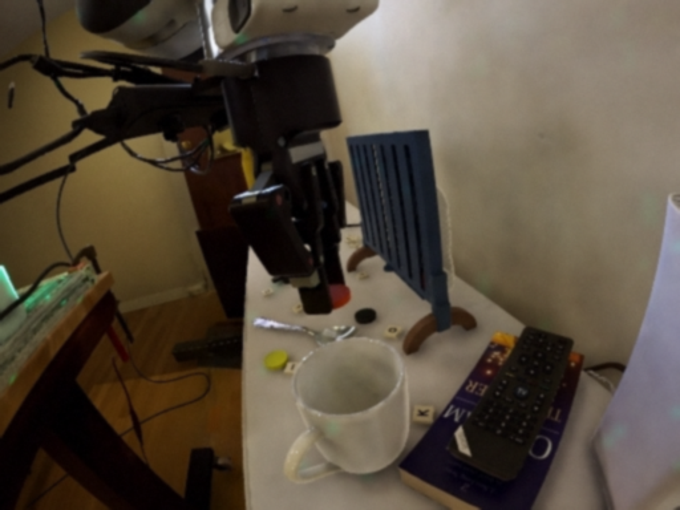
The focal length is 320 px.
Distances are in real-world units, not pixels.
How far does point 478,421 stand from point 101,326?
638mm

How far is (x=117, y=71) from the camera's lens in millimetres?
165

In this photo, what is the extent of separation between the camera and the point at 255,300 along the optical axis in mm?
561

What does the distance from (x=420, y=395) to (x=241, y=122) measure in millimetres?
291

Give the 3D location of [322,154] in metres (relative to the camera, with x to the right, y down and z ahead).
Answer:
(-0.013, -0.075, 0.228)

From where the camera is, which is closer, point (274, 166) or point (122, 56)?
point (122, 56)

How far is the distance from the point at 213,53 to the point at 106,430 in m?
0.600

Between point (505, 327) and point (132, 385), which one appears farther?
point (132, 385)

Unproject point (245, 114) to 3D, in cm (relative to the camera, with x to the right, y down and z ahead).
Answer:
(-5.5, -8.1, 16.5)

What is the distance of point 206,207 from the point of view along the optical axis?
199.1 cm

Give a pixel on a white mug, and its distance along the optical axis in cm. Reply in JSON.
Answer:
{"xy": [355, 426], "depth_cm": 17.7}

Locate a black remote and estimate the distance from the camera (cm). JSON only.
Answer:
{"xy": [504, 412], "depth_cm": 19.3}

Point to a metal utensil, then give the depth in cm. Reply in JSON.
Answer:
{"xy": [323, 335], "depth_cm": 41.9}

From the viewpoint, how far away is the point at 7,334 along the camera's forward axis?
0.246m

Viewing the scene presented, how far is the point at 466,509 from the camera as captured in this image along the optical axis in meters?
0.159

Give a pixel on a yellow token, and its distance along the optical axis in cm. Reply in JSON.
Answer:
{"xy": [278, 363], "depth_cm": 37.7}

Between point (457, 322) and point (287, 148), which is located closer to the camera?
point (287, 148)

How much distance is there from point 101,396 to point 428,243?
175.1cm

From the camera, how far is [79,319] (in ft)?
1.334

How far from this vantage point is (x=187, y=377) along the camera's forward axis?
1299 mm

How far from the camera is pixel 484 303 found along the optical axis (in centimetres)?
41.5
